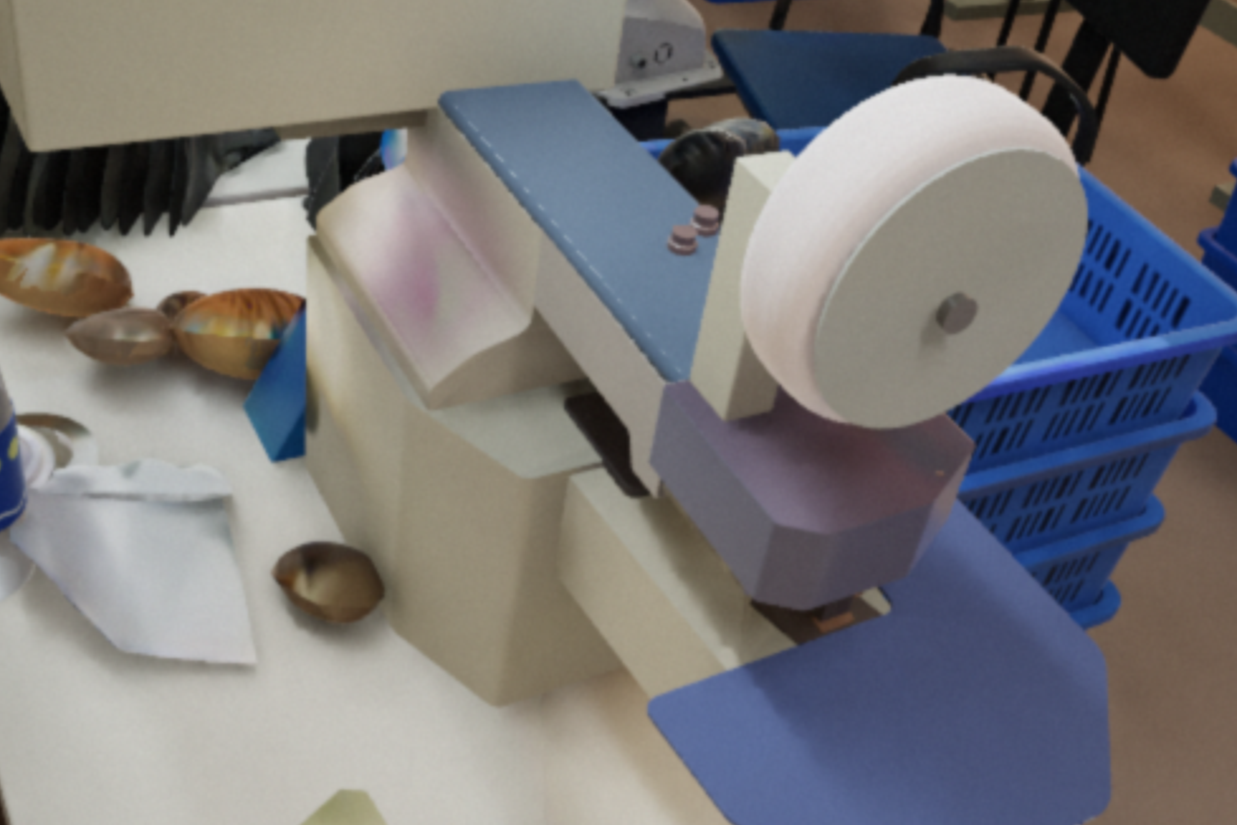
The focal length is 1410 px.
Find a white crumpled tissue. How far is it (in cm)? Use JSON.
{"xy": [180, 565], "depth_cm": 84.8}
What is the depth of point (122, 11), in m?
0.67
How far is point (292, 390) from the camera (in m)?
0.95
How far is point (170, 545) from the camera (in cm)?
85.6
